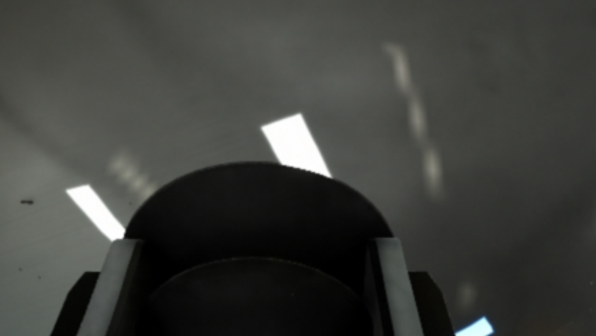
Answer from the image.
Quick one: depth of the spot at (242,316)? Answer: 8.4 centimeters
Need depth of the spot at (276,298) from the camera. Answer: 8.4 centimeters
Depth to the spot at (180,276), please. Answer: 8.8 centimeters
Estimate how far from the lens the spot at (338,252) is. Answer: 10.0 centimeters
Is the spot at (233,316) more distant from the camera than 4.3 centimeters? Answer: yes
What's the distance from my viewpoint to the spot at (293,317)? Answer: 8.5 centimeters
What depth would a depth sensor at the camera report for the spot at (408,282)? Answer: 9.3 centimeters
